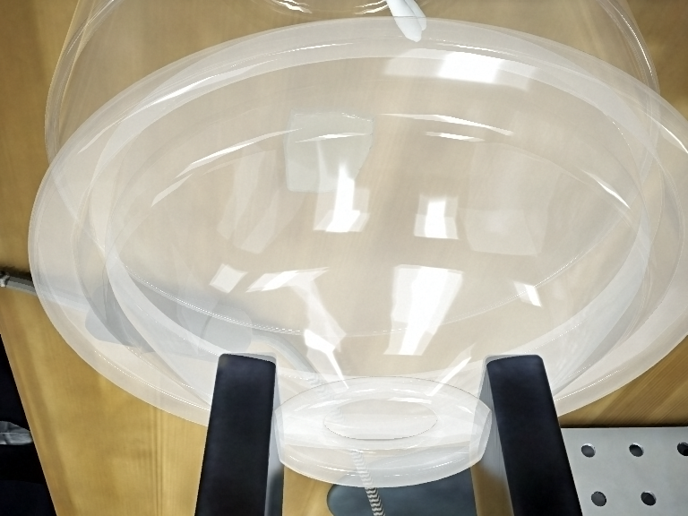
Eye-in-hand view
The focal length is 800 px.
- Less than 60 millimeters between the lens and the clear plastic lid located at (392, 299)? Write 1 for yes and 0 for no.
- 0
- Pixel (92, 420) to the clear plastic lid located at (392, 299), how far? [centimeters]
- 35.0 centimeters.
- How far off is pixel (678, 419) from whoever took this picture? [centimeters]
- 42.2 centimeters.
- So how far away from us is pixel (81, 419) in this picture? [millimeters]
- 403 millimeters.
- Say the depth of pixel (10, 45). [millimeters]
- 217 millimeters.
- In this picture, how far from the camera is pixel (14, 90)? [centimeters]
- 23.0 centimeters.
